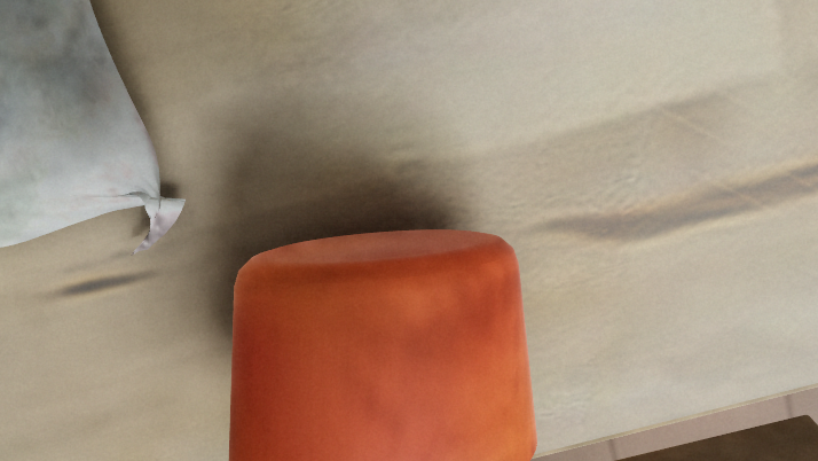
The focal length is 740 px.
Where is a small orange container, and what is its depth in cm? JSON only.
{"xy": [425, 340], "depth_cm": 14.2}
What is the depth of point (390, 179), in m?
0.194
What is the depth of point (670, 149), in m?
0.194
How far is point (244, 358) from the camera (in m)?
0.152
